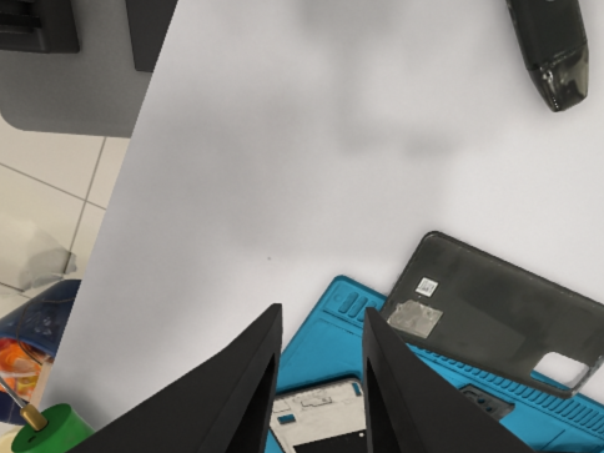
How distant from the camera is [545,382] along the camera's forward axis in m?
0.22

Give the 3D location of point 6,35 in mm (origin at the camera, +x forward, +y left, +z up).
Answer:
(609, 450, 300)

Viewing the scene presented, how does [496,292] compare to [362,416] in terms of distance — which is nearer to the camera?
[496,292]

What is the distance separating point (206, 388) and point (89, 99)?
31.82 inches

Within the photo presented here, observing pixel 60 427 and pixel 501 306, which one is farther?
pixel 60 427

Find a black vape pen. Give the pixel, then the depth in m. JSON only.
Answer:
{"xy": [557, 20], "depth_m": 0.127}

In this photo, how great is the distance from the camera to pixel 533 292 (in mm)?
196

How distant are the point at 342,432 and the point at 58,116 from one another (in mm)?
783

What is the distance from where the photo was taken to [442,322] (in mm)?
207

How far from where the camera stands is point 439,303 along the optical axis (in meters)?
0.20

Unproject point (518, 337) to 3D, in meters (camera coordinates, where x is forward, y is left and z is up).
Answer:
(0.209, -0.136, -0.069)

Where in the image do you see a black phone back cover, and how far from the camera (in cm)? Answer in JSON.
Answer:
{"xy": [502, 310], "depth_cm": 20.2}

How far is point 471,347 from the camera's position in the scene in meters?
0.21

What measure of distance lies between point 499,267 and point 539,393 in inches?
4.39

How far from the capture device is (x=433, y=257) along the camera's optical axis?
191 millimetres

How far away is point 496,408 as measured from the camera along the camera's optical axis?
0.23 meters

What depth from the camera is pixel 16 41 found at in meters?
0.61

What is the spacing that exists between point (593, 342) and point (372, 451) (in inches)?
8.13
